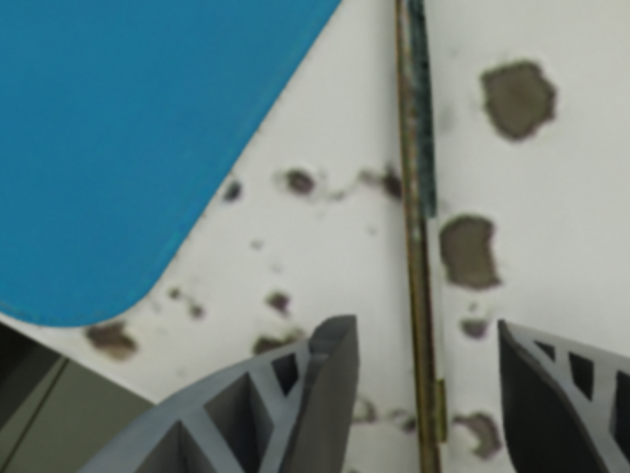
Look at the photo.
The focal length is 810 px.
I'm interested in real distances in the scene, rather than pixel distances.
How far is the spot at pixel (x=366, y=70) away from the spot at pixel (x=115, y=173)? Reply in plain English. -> roughly 42 millimeters
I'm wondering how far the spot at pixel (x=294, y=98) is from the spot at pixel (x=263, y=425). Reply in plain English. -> It's about 53 millimeters.
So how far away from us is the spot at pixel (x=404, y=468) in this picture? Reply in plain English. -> It's roughly 145 millimeters from the lens.
